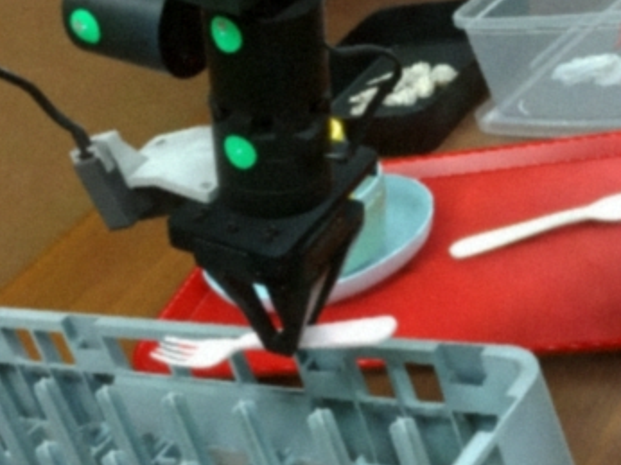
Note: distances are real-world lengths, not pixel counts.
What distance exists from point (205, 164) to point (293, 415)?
0.198 m

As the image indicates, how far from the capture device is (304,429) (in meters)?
0.865

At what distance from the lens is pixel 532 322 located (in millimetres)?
959

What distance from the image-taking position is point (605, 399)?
2.842 ft

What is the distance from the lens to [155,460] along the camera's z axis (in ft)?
3.053

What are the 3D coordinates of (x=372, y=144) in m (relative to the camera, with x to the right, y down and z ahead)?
(0.054, -0.077, 1.278)

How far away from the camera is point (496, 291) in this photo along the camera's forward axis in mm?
1009

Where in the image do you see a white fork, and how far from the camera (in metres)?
(370, 336), 0.738 metres

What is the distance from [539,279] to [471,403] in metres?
0.242

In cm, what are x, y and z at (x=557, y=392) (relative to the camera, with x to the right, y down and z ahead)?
(15.2, 9.8, 88.9)

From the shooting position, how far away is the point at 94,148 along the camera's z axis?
28.64 inches

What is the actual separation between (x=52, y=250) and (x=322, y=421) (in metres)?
0.616

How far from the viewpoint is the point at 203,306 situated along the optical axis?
1.129 meters

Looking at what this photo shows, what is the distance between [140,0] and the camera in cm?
67.6
